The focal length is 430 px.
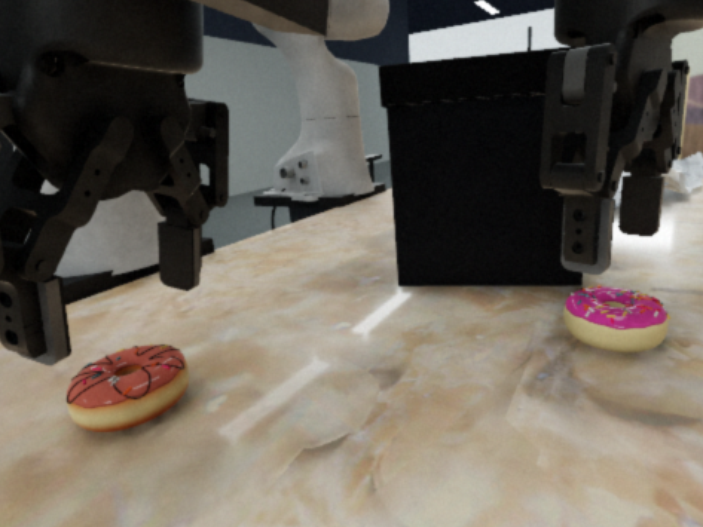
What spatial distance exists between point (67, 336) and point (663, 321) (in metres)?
0.289

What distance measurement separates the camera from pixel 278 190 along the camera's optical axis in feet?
2.828

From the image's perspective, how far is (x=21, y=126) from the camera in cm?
15.3

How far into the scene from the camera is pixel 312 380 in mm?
244

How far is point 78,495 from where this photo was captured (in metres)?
0.186

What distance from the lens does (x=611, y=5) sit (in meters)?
0.178

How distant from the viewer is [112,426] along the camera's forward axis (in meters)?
0.215

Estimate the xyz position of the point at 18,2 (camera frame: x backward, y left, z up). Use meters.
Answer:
(-0.143, 0.106, 0.084)

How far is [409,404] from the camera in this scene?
0.214 metres

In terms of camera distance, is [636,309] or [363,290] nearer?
[636,309]

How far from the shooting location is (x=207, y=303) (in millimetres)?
373

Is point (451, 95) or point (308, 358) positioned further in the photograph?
point (451, 95)

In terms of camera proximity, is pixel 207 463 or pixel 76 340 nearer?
pixel 207 463

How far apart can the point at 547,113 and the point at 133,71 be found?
0.578 feet

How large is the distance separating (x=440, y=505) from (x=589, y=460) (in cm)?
6.3

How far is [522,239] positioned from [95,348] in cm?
31.6

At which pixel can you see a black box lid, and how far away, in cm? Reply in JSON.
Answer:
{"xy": [517, 80], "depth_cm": 28.8}

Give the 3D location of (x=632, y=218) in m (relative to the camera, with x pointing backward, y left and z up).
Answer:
(-0.263, -0.181, 0.029)

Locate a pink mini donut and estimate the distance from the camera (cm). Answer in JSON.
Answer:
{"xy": [626, 325], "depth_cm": 22.5}
